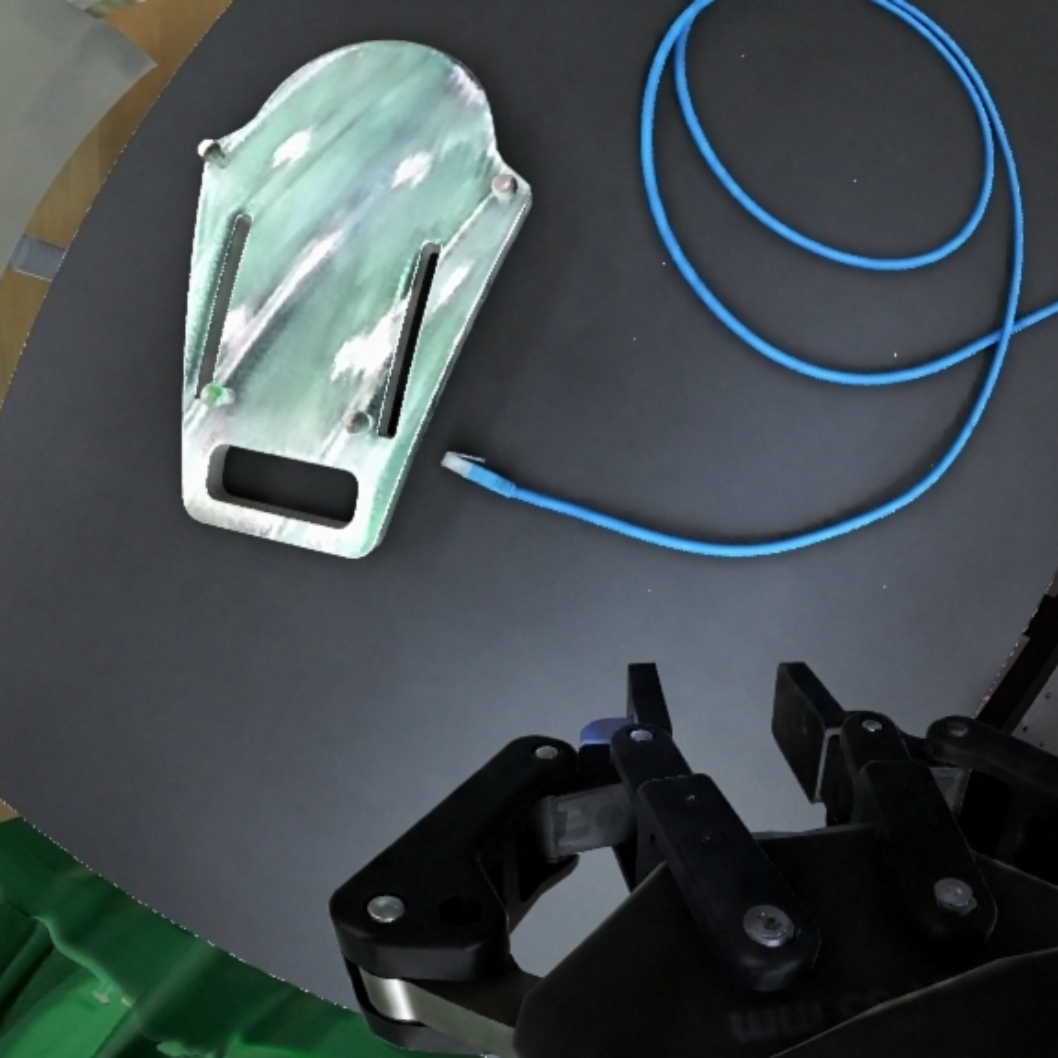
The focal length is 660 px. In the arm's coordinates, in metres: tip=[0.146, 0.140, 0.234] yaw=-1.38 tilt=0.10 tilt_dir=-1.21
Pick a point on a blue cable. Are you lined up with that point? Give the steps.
Blue cable: at (713, 162)
Spot straight below the gripper: (614, 552)
Offset right in the image ~ 0.054 m
Offset up in the image ~ 0.221 m
Image right, in the arm's axes = (cos(yaw), sin(yaw)) = (cos(-1.38), sin(-1.38)) = (0.190, -0.982)
Image up, in the arm's axes = (-sin(yaw), cos(yaw)) = (0.982, 0.190)
Move = offset right * image right + offset up * image up = 0.054 * (0.190, -0.982) + 0.221 * (0.982, 0.190) = (0.227, -0.011) m
New position = tip + move = (0.146, 0.140) + (0.227, -0.011) = (0.373, 0.129) m
Length of the move = sqrt(0.227**2 + (-0.011)**2) = 0.227 m
Lined up (within 0.02 m)? 0.227 >= 0.02, so no
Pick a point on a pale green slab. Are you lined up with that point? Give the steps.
Pale green slab: at (287, 204)
Spot straight below the gripper: (614, 552)
Offset right in the image ~ -0.176 m
Offset up in the image ~ 0.191 m
Image right, in the arm's axes = (cos(yaw), sin(yaw)) = (cos(-1.38), sin(-1.38)) = (0.190, -0.982)
Image up, in the arm's axes = (-sin(yaw), cos(yaw)) = (0.982, 0.190)
Move = offset right * image right + offset up * image up = -0.176 * (0.190, -0.982) + 0.191 * (0.982, 0.190) = (0.154, 0.209) m
New position = tip + move = (0.146, 0.140) + (0.154, 0.209) = (0.300, 0.349) m
Length of the move = sqrt(0.154**2 + 0.209**2) = 0.260 m
Lined up (within 0.02 m)? 0.260 >= 0.02, so no
